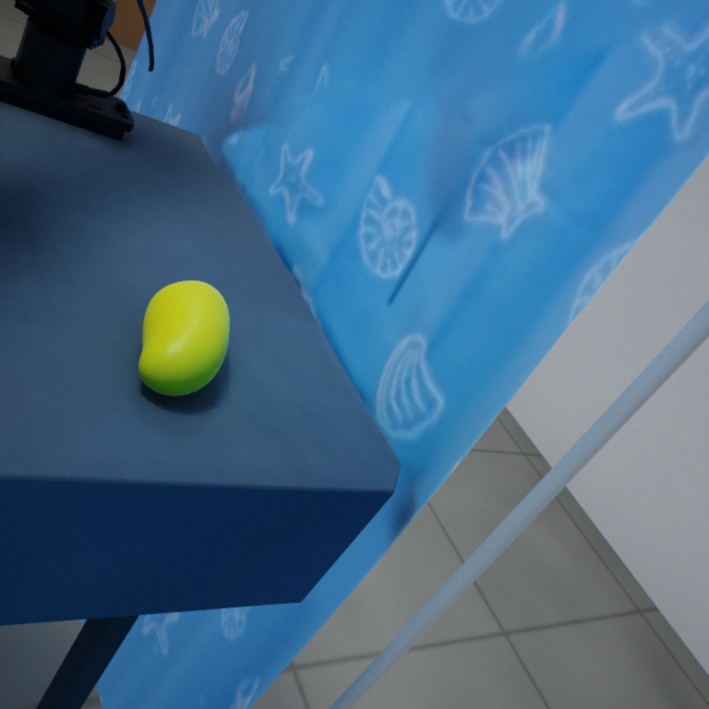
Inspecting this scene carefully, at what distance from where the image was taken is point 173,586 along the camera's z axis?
0.556 meters

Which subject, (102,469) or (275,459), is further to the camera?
(275,459)

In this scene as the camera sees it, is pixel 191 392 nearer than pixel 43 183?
Yes

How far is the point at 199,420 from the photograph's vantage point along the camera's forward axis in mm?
528

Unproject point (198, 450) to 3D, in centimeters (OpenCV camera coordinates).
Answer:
(-10.8, 6.7, 50.4)

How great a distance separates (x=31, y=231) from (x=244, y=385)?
22.1cm

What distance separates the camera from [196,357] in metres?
0.509

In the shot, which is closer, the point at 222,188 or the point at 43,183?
the point at 43,183

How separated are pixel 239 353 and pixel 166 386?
12.5cm

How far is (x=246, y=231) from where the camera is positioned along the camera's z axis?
825mm

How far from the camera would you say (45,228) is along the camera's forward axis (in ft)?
2.026

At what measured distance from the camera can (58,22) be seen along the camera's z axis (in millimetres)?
726

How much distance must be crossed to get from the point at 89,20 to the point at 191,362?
0.434 metres

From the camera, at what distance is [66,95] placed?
78.4 centimetres

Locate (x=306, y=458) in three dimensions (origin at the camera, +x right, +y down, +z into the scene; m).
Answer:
(-0.038, 0.080, 0.559)

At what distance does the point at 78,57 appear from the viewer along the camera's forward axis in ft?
2.521

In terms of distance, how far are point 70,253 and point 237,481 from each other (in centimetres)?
25.8
